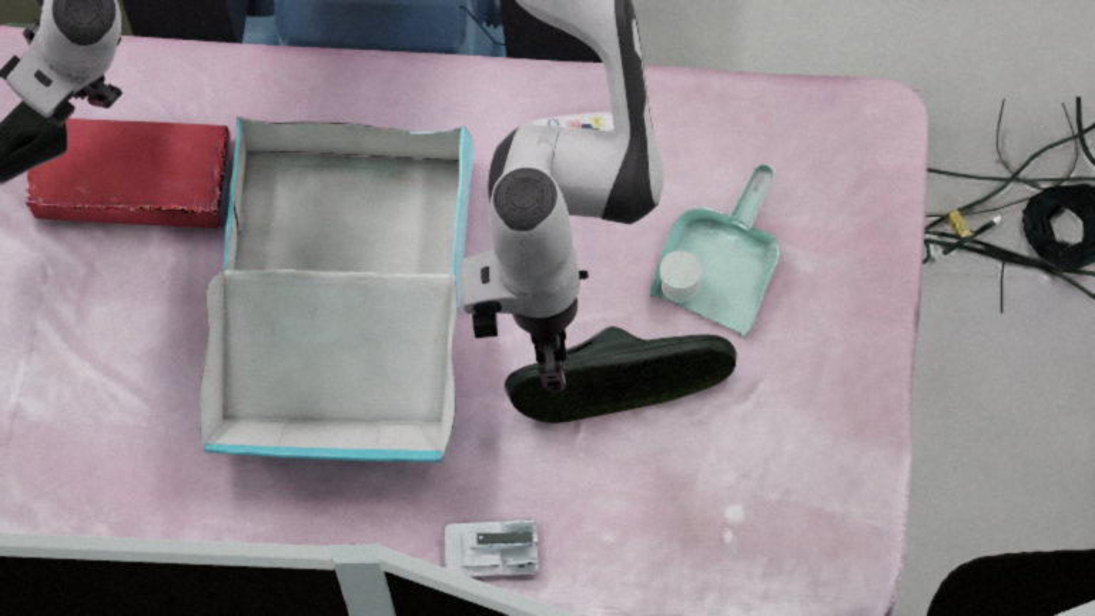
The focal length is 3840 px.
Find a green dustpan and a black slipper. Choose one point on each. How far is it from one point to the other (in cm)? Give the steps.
Green dustpan: at (725, 245), depth: about 462.6 cm
Black slipper: at (593, 384), depth: about 450.3 cm
Difference across the image: about 22.9 cm
Depth difference = 462.6 - 450.3 = 12.3 cm
Total distance = sqrt(difference across the image^2 + depth difference^2) = sqrt(22.9^2 + 12.3^2) = 26.0 cm
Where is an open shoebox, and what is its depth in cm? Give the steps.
Location: (312, 354)
Opposite edges: (323, 458), (346, 122)
Size in pixels = sqrt((346 - 323)^2 + (458 - 122)^2) = 337 px
Real size: about 42.3 cm
Distance = focal length * real size / size in pixels = 3840 * 42.3 / 337 = 482.0 cm
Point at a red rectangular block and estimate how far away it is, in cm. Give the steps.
Location: (166, 164)
Opposite edges: (124, 223), (130, 121)
Size in pixels = sqrt((130 - 124)^2 + (223 - 121)^2) = 102 px
Real size: about 12.4 cm
Distance = focal length * real size / size in pixels = 3840 * 12.4 / 102 = 466.8 cm
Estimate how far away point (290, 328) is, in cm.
454.5
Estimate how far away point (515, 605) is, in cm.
344.9
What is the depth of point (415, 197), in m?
4.666
